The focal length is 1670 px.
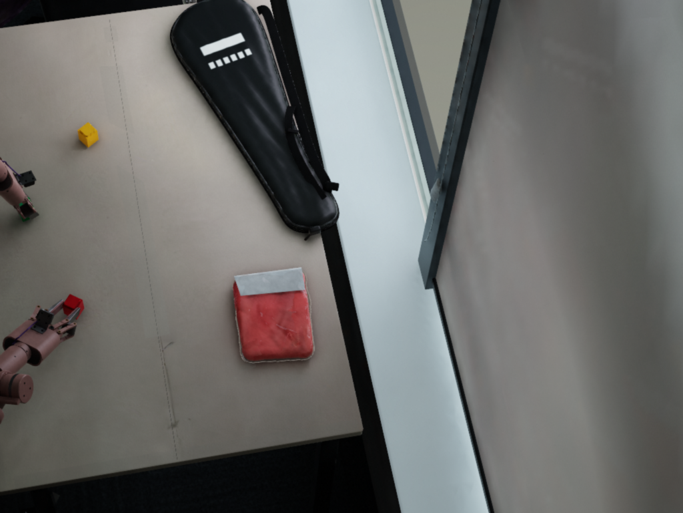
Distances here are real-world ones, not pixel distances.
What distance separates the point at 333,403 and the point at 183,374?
0.325 m

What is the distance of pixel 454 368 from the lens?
12.639ft

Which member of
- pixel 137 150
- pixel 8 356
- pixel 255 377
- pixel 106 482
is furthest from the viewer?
pixel 106 482

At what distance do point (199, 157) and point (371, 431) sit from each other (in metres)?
0.850

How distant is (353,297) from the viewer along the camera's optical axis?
13.522 ft

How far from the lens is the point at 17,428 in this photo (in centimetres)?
347.0

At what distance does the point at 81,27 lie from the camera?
3.938m

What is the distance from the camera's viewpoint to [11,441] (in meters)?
3.457

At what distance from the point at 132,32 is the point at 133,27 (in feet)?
0.050

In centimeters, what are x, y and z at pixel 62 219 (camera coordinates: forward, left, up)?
(370.0, 61.9, 8.2)

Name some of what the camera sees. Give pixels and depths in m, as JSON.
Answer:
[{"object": "red packet", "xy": [277, 294], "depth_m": 3.605}, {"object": "black racket bag", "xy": [269, 135], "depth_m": 3.793}]

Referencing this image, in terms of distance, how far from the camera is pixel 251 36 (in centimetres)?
390.8

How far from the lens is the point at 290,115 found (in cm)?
380.7

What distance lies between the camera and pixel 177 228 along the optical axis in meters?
3.706

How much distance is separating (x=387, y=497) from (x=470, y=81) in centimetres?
126.3

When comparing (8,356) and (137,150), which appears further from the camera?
(137,150)

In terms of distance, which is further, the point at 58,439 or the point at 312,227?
the point at 312,227

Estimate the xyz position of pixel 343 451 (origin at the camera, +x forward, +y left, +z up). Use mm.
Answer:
(4326, -6, -506)
